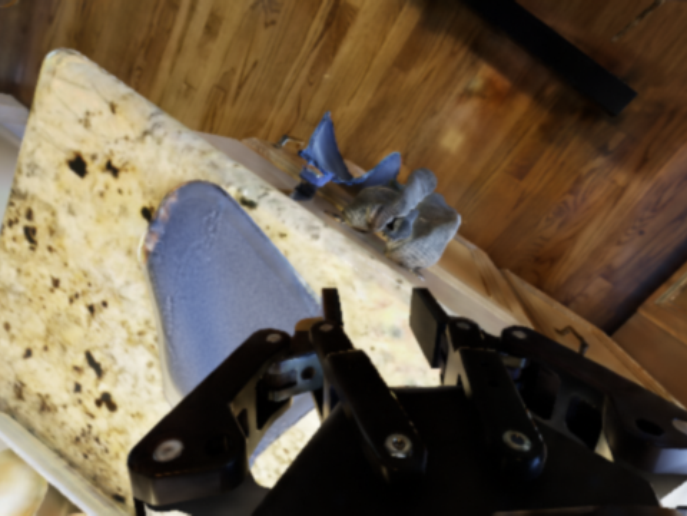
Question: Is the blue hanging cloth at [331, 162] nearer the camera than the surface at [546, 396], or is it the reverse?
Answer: the surface at [546, 396]

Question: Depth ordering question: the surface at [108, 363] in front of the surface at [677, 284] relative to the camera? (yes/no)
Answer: yes

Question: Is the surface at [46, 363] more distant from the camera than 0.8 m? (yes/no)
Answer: no

